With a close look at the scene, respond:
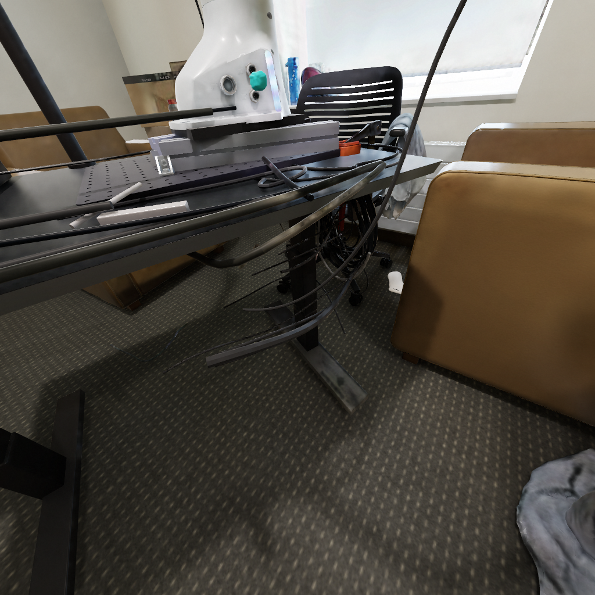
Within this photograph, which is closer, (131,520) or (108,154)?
(131,520)

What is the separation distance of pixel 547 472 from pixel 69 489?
121.9cm

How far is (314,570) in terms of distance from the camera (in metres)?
0.55

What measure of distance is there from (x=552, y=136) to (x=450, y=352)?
821mm

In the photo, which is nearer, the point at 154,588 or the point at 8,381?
the point at 154,588

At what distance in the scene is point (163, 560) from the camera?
0.58 metres

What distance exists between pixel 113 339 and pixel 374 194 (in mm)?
1355

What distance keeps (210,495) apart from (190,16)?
8.302 ft

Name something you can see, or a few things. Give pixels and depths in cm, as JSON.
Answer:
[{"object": "wire", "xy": [368, 232], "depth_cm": 13.8}, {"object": "blue cylinder", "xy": [296, 90], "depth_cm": 151.9}, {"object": "black chair", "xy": [373, 74], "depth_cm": 100.7}, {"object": "cord", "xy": [268, 174], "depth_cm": 36.4}]

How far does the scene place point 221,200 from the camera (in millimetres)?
312

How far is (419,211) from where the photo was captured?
1.32 m

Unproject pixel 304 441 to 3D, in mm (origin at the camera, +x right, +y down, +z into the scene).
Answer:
(21, 447, 754)

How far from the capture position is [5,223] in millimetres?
236

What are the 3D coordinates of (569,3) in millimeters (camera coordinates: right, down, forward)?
(918, -993, 821)

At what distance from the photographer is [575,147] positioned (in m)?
0.82

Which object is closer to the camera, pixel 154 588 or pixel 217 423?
pixel 154 588

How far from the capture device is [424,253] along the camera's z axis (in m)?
0.64

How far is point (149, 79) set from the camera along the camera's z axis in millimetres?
1441
